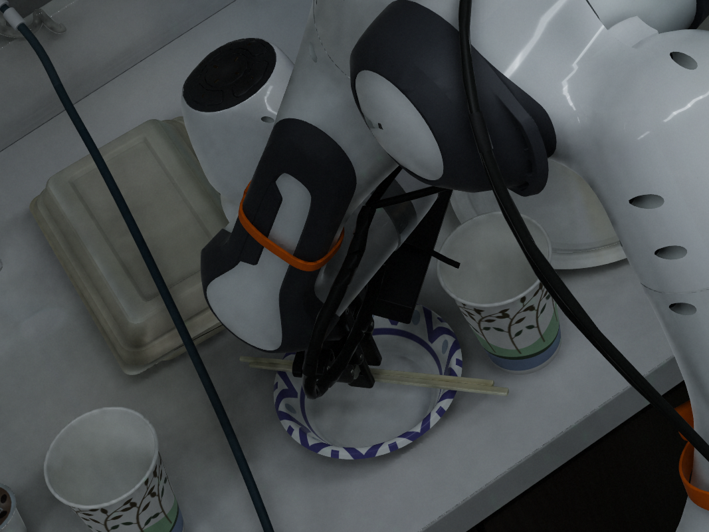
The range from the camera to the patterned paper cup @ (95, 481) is 1.94 m.
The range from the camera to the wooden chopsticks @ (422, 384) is 1.92 m.
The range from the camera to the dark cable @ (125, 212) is 1.98 m.
